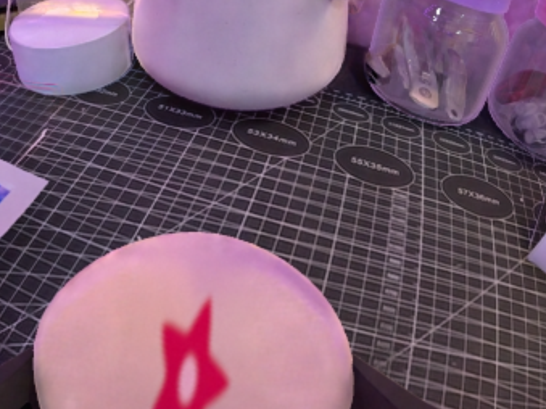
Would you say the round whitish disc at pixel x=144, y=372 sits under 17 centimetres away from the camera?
Yes

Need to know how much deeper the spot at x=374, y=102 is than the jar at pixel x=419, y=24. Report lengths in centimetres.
Approx. 5.4 centimetres

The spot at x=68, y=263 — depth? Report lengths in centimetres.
Approx. 20.1 centimetres

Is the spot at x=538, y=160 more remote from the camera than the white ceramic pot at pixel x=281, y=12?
Yes

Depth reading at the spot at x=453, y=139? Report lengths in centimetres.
Approx. 31.0 centimetres

